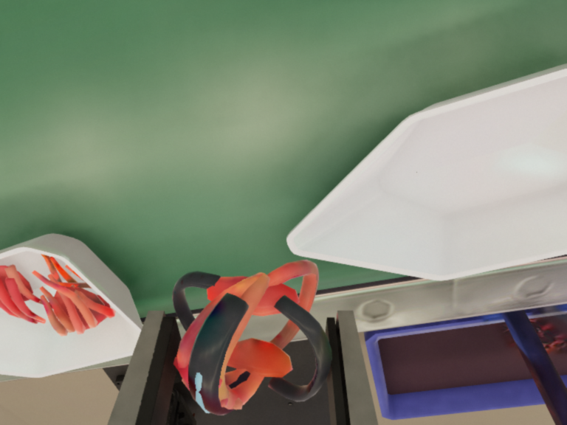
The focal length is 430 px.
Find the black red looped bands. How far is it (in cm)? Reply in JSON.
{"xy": [202, 348], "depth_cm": 9.2}
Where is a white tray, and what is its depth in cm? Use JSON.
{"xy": [435, 178], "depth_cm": 18.0}
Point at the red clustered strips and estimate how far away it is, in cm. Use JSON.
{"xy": [74, 310], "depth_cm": 21.2}
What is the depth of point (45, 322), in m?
0.24
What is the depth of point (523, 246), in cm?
17.9
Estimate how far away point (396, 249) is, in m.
0.18
